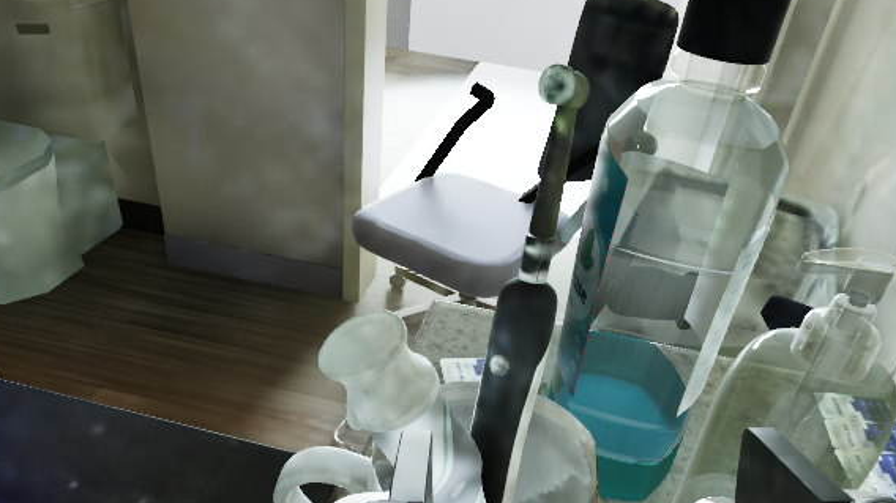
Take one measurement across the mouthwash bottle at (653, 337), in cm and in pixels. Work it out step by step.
Physical size ≈ 22.6 cm
Edges: (617, 499), (716, 61)
Size in the image = √((716 - 617)² + (499 - 61)²) = 449 px
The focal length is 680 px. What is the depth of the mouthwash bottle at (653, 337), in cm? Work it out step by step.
Distance = focal length × physical size / size in the image = 680 × 22.6 / 449 = 34.2 cm
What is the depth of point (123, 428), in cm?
54.4
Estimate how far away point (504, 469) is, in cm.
27.7
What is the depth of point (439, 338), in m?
0.50
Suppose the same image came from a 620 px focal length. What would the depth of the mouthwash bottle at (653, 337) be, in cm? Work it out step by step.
Distance = focal length × physical size / size in the image = 620 × 22.6 / 449 = 31.2 cm
